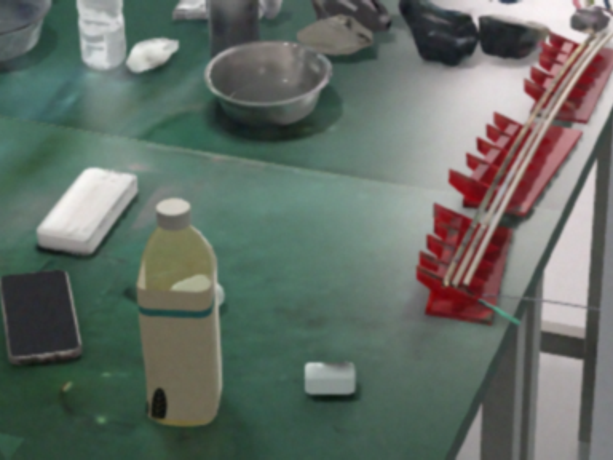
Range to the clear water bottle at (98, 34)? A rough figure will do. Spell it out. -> two hundred sixty-one centimetres
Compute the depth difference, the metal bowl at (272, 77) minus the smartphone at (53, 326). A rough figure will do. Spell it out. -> forty-six centimetres
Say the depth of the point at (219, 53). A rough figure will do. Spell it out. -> two hundred sixty-one centimetres
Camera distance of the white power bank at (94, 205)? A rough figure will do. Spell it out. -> two hundred thirty-three centimetres
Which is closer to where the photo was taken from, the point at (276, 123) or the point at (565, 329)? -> the point at (276, 123)
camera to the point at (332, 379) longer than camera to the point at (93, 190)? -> no
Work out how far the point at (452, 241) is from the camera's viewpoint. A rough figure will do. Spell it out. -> two hundred twenty-three centimetres
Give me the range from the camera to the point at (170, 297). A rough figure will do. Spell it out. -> one hundred ninety-four centimetres
